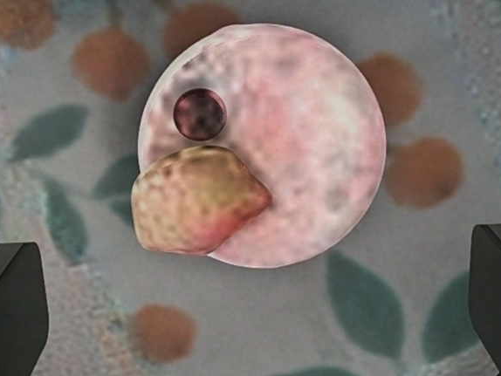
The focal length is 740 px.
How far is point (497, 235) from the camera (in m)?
0.136
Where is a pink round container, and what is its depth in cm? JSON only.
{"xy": [243, 98], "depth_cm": 18.8}
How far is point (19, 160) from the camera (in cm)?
22.2
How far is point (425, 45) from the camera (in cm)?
21.5
